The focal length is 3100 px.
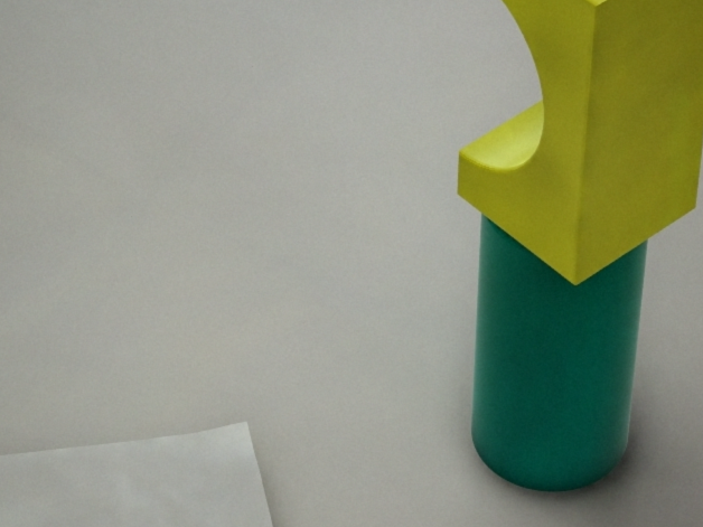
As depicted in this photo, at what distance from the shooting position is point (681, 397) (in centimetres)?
57.4

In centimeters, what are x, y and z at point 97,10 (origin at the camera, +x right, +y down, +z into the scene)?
(-5.3, -5.3, 65.0)

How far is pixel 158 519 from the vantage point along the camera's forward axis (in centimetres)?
55.1

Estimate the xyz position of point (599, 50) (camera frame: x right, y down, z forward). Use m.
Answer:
(0.038, -0.033, 0.474)

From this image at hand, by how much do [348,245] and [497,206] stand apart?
89 mm

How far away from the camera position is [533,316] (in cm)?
52.6

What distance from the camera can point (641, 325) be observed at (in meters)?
0.587

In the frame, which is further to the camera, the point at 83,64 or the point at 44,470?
the point at 83,64

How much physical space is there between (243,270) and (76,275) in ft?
0.105

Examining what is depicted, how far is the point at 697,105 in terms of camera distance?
0.504 meters

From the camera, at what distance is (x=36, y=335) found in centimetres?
58.4

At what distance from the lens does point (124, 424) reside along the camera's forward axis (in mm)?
568

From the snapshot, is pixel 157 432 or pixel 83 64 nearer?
pixel 157 432

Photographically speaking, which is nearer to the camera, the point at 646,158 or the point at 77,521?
the point at 646,158

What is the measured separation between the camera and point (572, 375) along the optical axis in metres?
0.535

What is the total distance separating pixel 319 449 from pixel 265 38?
114mm

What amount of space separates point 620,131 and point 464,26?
15.9 cm
